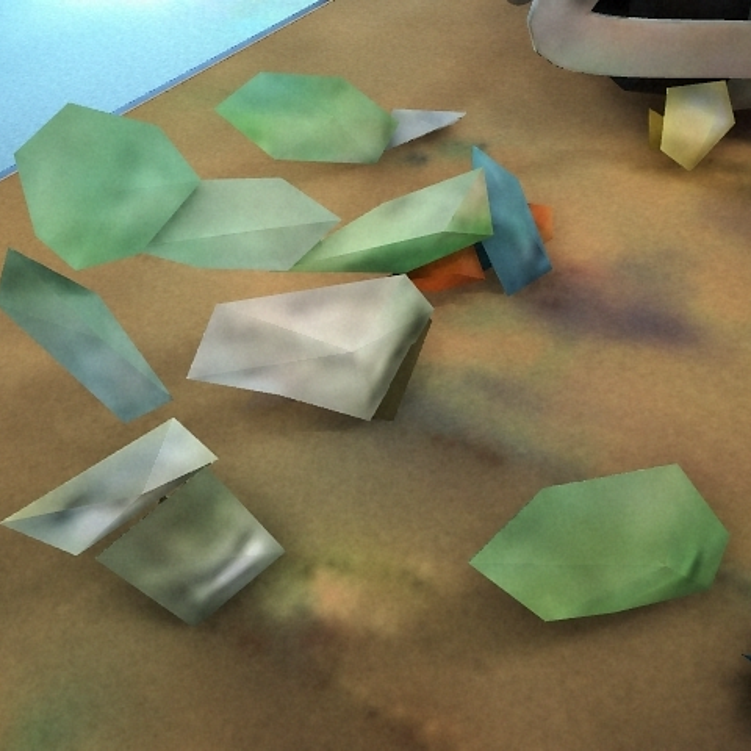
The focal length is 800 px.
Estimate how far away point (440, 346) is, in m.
0.298
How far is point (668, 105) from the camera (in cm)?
33.7
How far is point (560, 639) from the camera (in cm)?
21.2
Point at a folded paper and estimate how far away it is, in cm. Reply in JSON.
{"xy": [205, 545], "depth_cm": 22.7}
